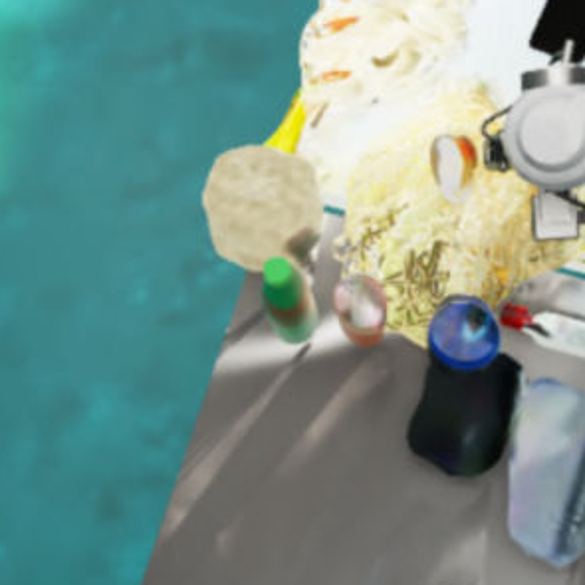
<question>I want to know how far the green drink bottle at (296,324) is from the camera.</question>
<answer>1.66 m.</answer>
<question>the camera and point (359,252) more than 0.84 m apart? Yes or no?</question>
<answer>Yes.</answer>
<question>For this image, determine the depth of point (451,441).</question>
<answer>1.68 m.</answer>
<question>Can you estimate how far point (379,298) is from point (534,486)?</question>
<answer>0.27 m.</answer>
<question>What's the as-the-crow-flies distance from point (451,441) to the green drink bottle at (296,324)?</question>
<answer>0.22 m.</answer>
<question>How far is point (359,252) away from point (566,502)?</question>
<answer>0.37 m.</answer>
